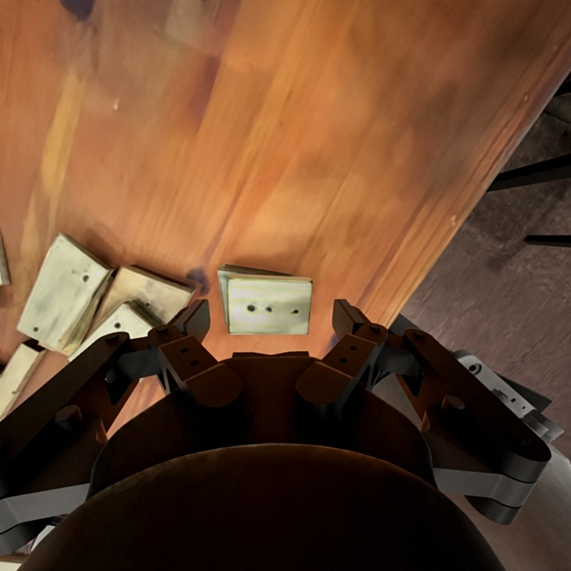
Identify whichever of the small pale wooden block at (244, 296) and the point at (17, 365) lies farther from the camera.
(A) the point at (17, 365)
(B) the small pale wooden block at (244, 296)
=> A
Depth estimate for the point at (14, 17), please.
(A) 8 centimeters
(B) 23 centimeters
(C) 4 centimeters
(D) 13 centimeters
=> D
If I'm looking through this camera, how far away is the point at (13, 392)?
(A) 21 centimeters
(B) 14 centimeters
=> A
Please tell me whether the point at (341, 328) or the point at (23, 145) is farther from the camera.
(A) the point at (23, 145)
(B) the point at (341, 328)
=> A
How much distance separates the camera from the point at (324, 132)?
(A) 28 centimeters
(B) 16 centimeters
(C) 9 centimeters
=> B
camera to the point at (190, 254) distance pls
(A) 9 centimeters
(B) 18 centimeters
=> B
